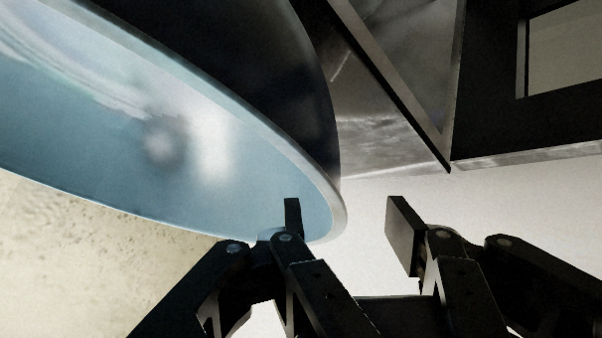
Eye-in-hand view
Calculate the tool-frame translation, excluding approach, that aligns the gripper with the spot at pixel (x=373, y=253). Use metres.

right: 0.082 m, then down: 0.153 m

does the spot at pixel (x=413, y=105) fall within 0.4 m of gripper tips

yep

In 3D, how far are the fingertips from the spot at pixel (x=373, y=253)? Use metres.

0.265 m

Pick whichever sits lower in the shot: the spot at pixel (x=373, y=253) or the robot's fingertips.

the spot at pixel (x=373, y=253)

